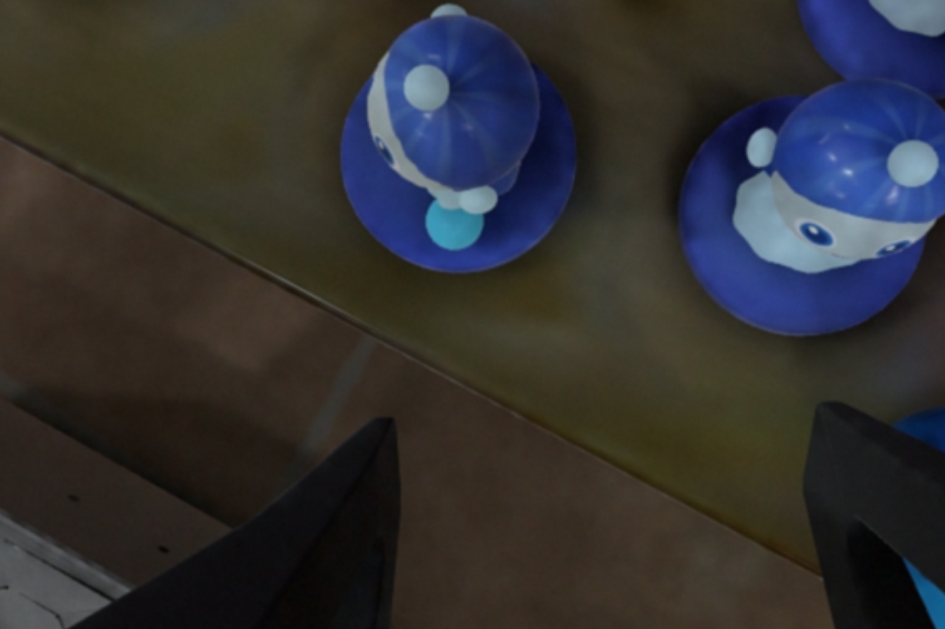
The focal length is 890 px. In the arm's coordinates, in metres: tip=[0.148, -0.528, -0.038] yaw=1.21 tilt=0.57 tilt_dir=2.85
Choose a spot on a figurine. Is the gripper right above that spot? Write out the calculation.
Figurine: at (807, 227)
Going straight down, the gripper lands at: (585, 417)
Error right in the image ~ 0.031 m
Error up in the image ~ 0.031 m
Image right, in the arm's axes = (cos(yaw), sin(yaw)) = (cos(1.21), sin(1.21)) = (0.353, 0.936)
Image up, in the arm's axes = (-sin(yaw), cos(yaw)) = (-0.936, 0.353)
Move = error right * image right + error up * image up = 0.031 * (0.353, 0.936) + 0.031 * (-0.936, 0.353) = (-0.018, 0.040) m
Target = tip + move = (0.148, -0.528) + (-0.018, 0.040) = (0.130, -0.488) m
Length of the move = sqrt((-0.018)**2 + 0.040**2) = 0.044 m
Lined up (within 0.02 m)? 0.044 >= 0.02, so no
